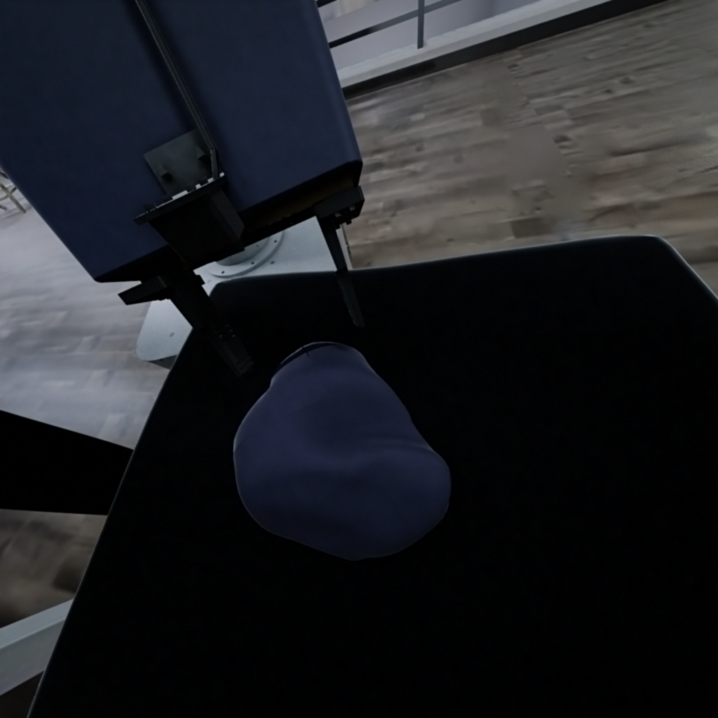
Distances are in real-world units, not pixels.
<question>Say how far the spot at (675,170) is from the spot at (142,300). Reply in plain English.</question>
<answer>Around 1.610 m.</answer>
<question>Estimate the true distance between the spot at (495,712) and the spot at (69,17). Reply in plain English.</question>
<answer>Around 0.358 m.</answer>
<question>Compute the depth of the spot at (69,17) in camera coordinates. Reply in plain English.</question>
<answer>I'd say 0.076 m.</answer>
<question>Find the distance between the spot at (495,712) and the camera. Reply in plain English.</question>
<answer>0.115 m from the camera.</answer>
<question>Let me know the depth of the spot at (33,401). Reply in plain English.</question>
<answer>1.028 m, roughly.</answer>
